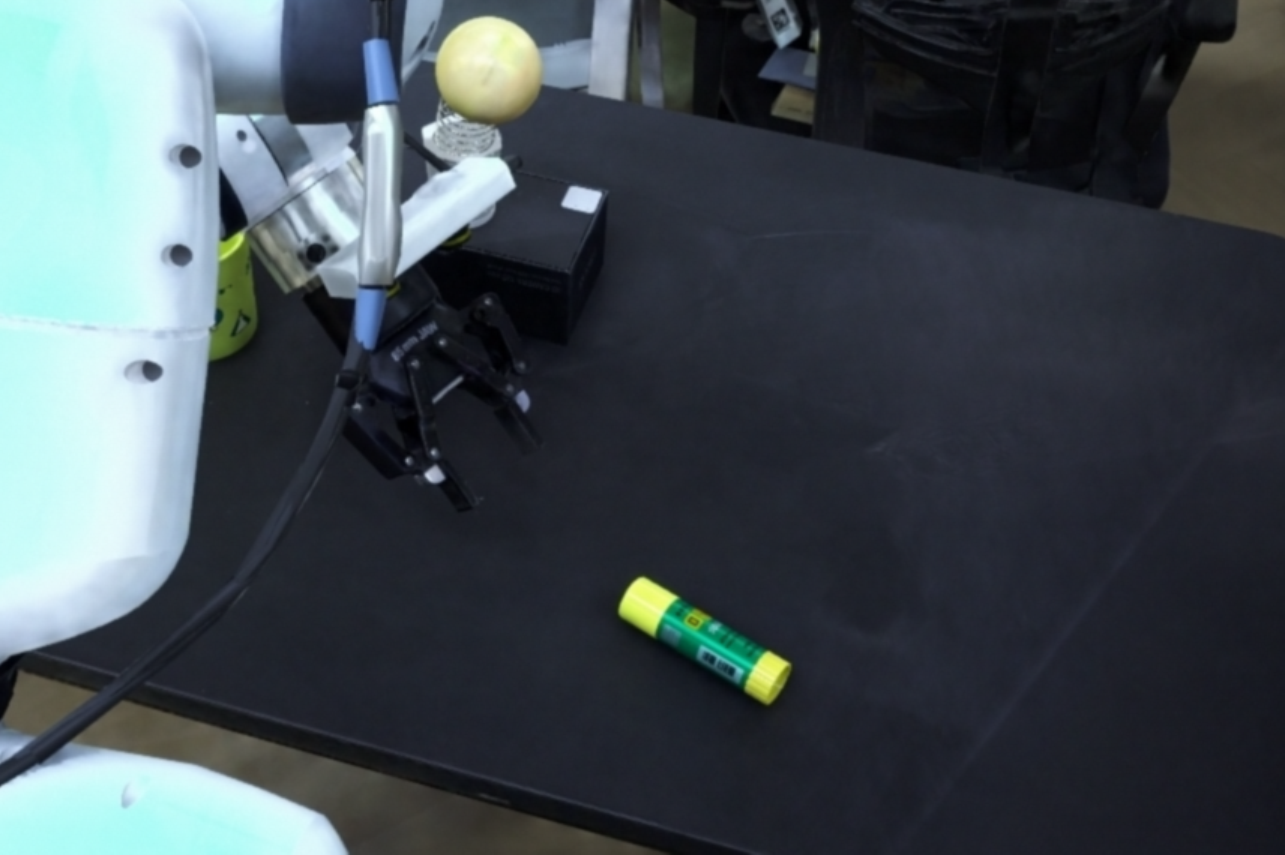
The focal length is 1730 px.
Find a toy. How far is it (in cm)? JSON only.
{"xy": [485, 80], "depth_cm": 114.5}
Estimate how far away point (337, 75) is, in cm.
57.7
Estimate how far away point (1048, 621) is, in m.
1.154
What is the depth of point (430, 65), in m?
1.557
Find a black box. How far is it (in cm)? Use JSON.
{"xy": [518, 224], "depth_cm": 129.7}
